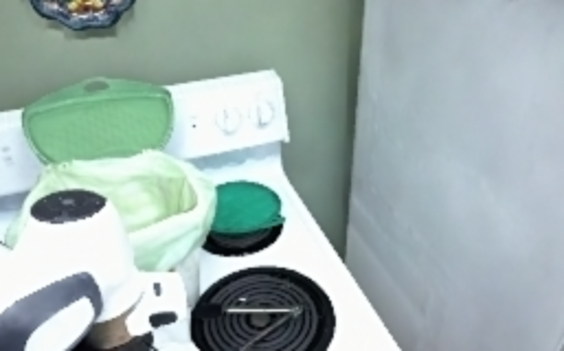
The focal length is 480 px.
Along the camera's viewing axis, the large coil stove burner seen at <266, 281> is 34.4 inches out.
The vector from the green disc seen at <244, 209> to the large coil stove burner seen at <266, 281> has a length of 8.3 inches.
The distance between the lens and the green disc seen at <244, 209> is 40.8 inches.
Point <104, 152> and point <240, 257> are 12.6 inches apart.
